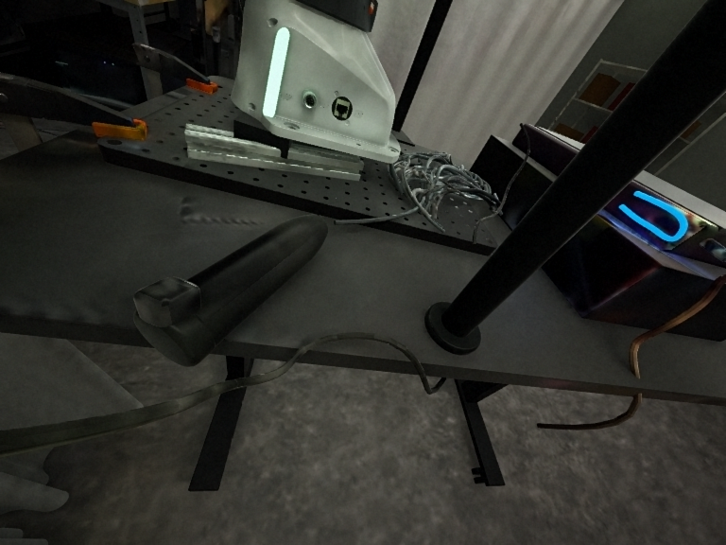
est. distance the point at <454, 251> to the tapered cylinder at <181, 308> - 29.8 centimeters
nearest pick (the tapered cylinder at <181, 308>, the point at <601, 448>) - the tapered cylinder at <181, 308>
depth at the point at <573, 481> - 107.9 centimeters
